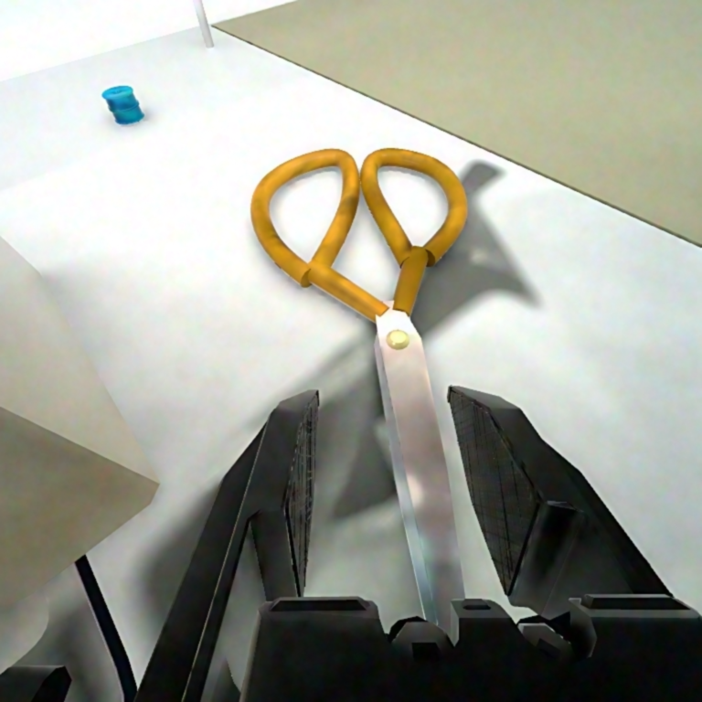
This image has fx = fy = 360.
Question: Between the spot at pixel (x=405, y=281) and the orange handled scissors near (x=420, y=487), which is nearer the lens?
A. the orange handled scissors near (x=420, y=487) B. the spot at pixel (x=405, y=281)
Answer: A. the orange handled scissors near (x=420, y=487)

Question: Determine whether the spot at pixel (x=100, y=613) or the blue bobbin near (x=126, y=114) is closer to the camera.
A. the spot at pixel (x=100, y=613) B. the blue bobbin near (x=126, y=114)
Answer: A. the spot at pixel (x=100, y=613)

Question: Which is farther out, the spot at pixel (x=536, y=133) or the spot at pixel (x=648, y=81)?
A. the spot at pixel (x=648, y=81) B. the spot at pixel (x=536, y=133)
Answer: A. the spot at pixel (x=648, y=81)

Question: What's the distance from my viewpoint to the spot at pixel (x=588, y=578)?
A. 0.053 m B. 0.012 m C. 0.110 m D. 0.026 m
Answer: A. 0.053 m

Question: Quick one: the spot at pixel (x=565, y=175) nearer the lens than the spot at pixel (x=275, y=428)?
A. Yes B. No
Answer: B. No

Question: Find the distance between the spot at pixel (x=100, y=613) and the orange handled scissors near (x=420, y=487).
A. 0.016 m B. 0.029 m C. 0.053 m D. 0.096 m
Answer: D. 0.096 m

